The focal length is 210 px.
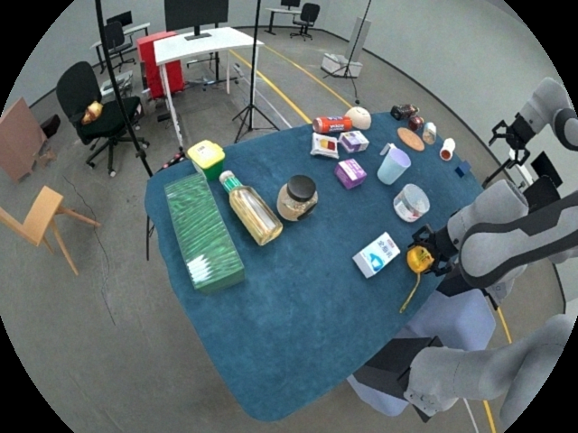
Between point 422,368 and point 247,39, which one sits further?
point 247,39

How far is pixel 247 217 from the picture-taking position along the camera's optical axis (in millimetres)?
441

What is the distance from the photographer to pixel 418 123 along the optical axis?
85.3cm

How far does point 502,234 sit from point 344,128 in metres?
0.642

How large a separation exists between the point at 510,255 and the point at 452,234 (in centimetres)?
19.0

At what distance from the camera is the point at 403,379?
344 mm

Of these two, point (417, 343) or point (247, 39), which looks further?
point (247, 39)

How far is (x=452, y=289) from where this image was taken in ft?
2.187

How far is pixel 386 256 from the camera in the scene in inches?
18.31

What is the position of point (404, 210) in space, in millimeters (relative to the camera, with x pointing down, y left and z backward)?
(-17, -340, -557)

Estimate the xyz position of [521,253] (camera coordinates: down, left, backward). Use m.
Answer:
(0.046, -0.294, -0.145)

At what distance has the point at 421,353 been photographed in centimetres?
37.7

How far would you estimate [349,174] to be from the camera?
57.1 centimetres

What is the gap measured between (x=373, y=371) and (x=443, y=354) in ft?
0.786

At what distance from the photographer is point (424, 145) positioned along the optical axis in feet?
2.680

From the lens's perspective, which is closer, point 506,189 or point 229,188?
point 506,189

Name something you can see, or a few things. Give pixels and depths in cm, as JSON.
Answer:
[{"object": "clear jar", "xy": [289, 213], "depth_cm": 47.4}, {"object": "tape measure", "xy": [416, 262], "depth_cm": 46.5}, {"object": "white milk carton", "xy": [382, 251], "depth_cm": 47.0}, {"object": "large dark bottle", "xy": [407, 108], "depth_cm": 88.1}]

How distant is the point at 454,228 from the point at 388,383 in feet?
1.522
